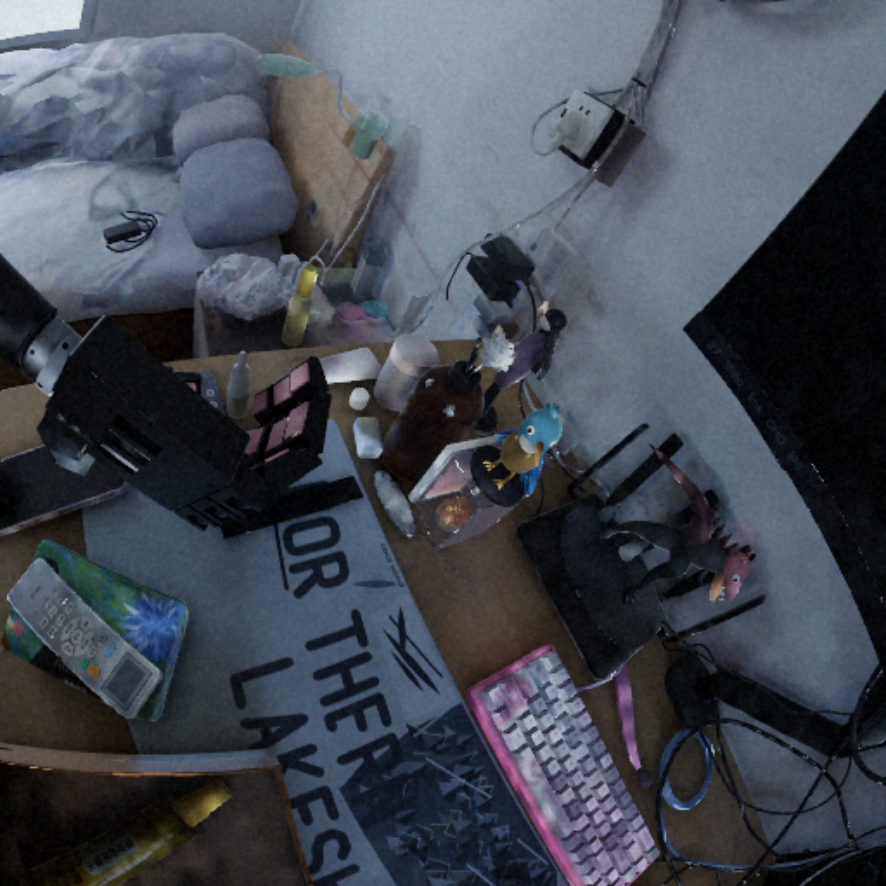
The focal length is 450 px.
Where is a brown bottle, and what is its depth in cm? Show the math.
Pixel: (443, 419)
Endpoints: (415, 382), (477, 423)
Span in the image = sqrt((477 - 415)^2 + (423 - 382)^2) = 74 px
Actual span ≈ 7.3 cm
Distance from the camera = focal length * actual span / span in the image = 450 * 7.3 / 74 = 44.4 cm
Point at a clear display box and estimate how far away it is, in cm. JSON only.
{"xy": [471, 516], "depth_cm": 41.0}
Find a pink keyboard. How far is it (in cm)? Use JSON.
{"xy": [587, 853], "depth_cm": 30.0}
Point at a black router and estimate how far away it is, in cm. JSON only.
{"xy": [608, 660], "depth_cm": 44.4}
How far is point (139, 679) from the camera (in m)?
0.228
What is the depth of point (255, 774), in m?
0.268
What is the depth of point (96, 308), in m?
0.792
